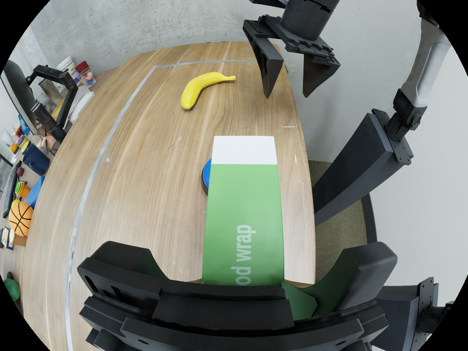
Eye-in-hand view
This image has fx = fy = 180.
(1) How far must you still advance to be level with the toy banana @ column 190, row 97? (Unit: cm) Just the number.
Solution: 28.9
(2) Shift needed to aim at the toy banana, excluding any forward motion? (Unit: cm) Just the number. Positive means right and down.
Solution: [-11.7, -19.8]
